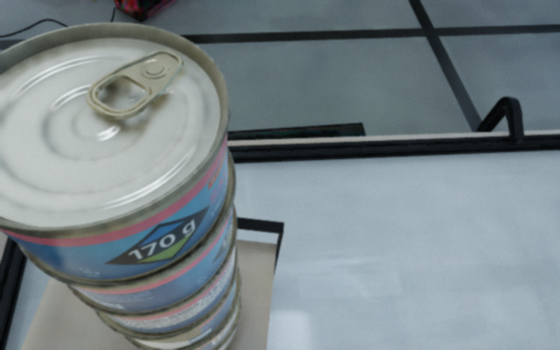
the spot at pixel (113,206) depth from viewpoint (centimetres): 10.7
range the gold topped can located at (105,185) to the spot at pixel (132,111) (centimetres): 2.7
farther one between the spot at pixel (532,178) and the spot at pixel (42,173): spot at pixel (532,178)
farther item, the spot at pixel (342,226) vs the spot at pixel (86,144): spot at pixel (342,226)
